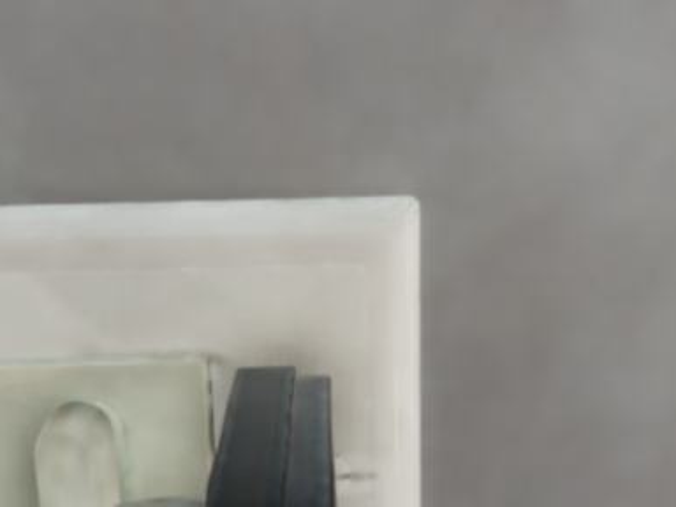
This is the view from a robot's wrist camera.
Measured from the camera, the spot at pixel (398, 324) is 0.14 metres away.
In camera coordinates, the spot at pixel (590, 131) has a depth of 0.14 metres.
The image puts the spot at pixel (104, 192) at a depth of 0.14 metres.
